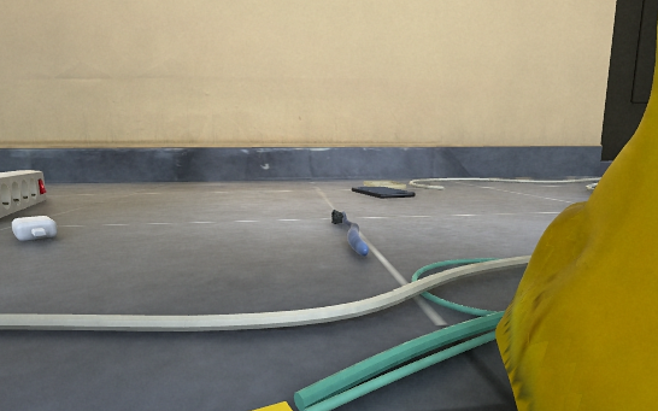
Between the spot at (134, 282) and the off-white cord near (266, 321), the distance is 5.1 inches.
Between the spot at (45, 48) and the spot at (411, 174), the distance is 43.8 inches.
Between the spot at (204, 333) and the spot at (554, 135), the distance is 57.2 inches.
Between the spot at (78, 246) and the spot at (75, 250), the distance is 0.6 inches.
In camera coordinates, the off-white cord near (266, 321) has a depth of 7.5 inches.
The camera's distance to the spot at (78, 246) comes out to 15.1 inches.
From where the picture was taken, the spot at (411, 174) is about 51.4 inches away.
